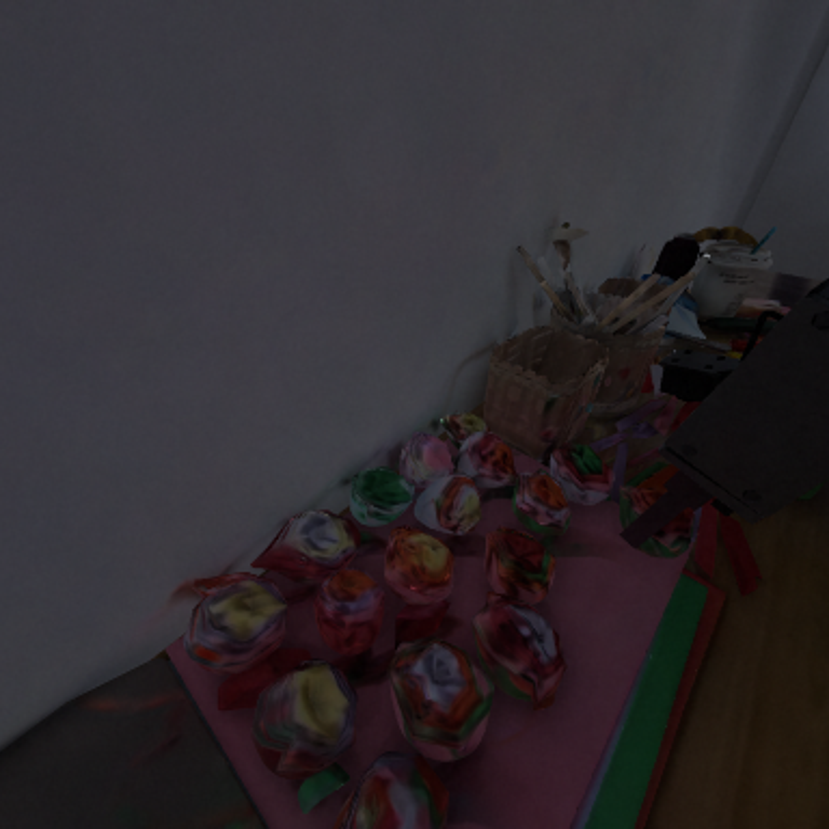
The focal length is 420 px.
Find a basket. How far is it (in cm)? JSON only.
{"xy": [538, 378], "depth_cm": 35.8}
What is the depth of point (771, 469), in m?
0.151
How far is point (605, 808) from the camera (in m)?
0.198
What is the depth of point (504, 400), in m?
0.396
